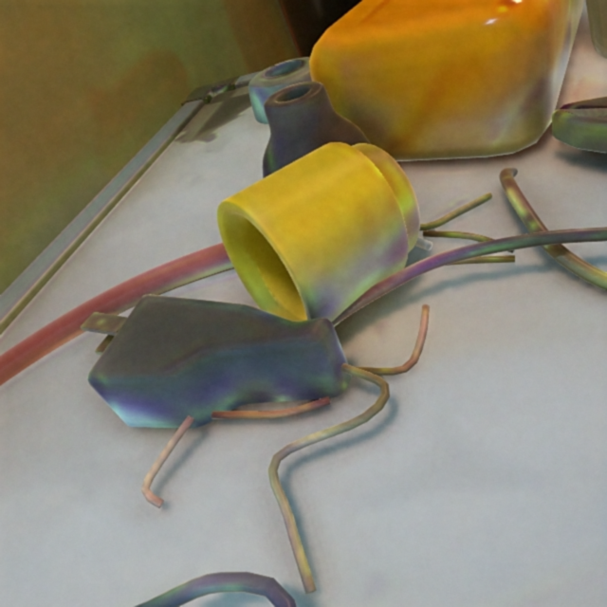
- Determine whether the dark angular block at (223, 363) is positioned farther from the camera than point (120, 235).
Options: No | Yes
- No
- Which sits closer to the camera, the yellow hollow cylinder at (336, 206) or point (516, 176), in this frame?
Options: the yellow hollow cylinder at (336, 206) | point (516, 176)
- the yellow hollow cylinder at (336, 206)
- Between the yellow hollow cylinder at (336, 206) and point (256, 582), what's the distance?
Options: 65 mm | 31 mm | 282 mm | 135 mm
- 65 mm
